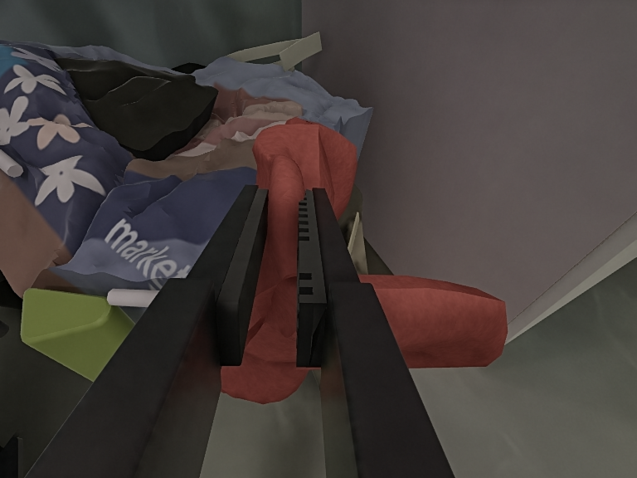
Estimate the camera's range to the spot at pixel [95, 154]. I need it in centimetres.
roughly 30.6 centimetres
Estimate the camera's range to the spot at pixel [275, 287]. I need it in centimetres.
roughly 9.3 centimetres
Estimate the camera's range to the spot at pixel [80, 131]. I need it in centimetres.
roughly 31.5 centimetres
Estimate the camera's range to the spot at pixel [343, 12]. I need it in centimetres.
roughly 47.9 centimetres
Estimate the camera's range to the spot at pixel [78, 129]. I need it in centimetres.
roughly 31.5 centimetres
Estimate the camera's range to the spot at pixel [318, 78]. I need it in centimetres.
roughly 60.9 centimetres
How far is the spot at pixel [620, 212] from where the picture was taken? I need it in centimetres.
roughly 26.9 centimetres
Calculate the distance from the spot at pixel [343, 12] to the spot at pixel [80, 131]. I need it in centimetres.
roughly 37.1 centimetres
